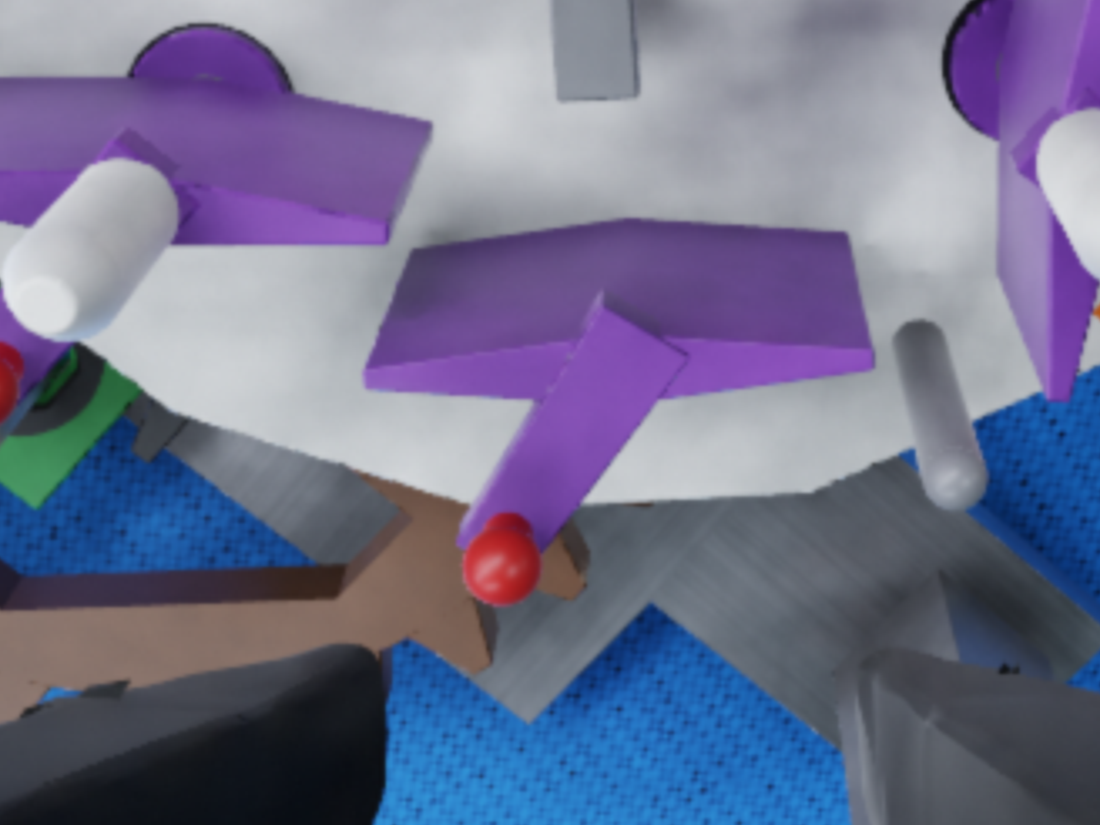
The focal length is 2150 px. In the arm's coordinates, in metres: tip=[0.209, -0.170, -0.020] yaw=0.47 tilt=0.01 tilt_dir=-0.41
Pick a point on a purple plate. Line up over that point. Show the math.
Purple plate: pixel (1094, 169)
Going straight down, the gripper lands at: (640, 397)
Error right in the image: about 0.032 m
Error up in the image: about 0.034 m
Image right, in the arm's axes = (cos(yaw), sin(yaw)) = (cos(0.47), sin(0.47)) = (0.892, 0.453)
Image up, in the arm's axes = (-sin(yaw), cos(yaw)) = (-0.453, 0.892)
Move = error right * image right + error up * image up = 0.032 * (0.892, 0.453) + 0.034 * (-0.453, 0.892) = (0.013, 0.045) m
Target = tip + move = (0.209, -0.170) + (0.013, 0.045) = (0.222, -0.125) m
Distance to move = sqrt(0.013^2 + 0.045^2) = 0.047 m
Lined up before the move (within 0.02 m)? 0.047 >= 0.02, so no
